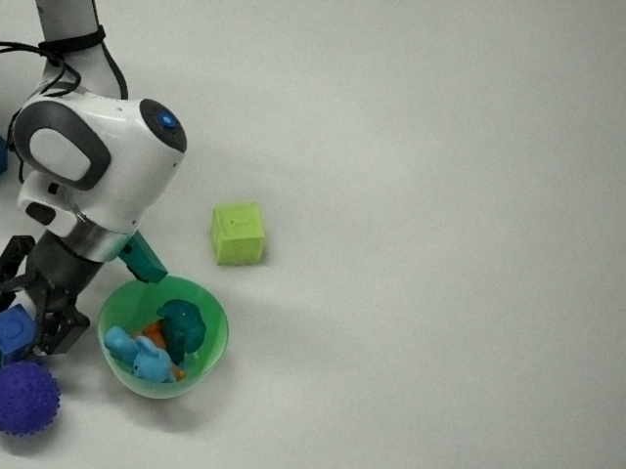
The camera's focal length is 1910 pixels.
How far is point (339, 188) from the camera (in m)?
2.45
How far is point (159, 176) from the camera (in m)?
2.05
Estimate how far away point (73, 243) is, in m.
2.09
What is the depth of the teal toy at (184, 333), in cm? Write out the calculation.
Actual size ~ 6.7 cm
Endpoints: (172, 299), (191, 353)
Size in the image = sqrt((191 - 172)**2 + (353 - 299)**2) = 57 px
Distance = focal length * actual size / size in the image = 1910 * 6.7 / 57 = 224.5 cm
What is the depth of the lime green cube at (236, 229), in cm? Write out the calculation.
Actual size ~ 7.5 cm
Endpoints: (234, 203), (240, 263)
Size in the image = sqrt((240 - 234)**2 + (263 - 203)**2) = 60 px
Distance = focal length * actual size / size in the image = 1910 * 7.5 / 60 = 238.8 cm
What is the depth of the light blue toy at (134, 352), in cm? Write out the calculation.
Actual size ~ 9.7 cm
Endpoints: (107, 332), (174, 382)
Size in the image = sqrt((174 - 107)**2 + (382 - 332)**2) = 84 px
Distance = focal length * actual size / size in the image = 1910 * 9.7 / 84 = 220.6 cm
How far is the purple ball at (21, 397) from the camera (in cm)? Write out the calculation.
Actual size ~ 8.3 cm
Endpoints: (14, 363), (30, 435)
Size in the image = sqrt((30 - 14)**2 + (435 - 363)**2) = 74 px
Distance = focal length * actual size / size in the image = 1910 * 8.3 / 74 = 214.2 cm
